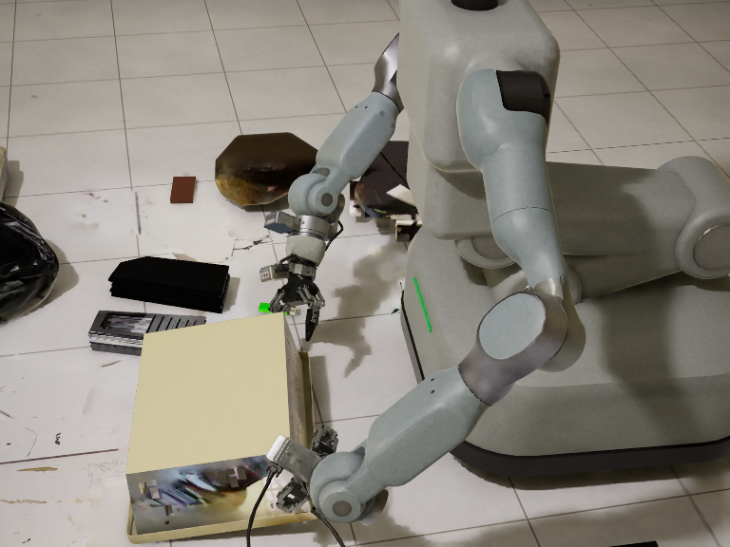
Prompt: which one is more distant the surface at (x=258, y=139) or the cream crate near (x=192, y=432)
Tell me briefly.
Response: The surface at (x=258, y=139) is further away.

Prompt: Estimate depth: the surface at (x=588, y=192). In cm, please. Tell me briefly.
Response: Around 193 centimetres.

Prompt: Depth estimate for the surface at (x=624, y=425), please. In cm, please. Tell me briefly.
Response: The depth is 192 centimetres.

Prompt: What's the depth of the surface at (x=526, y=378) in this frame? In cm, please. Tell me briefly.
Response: Maybe 186 centimetres.

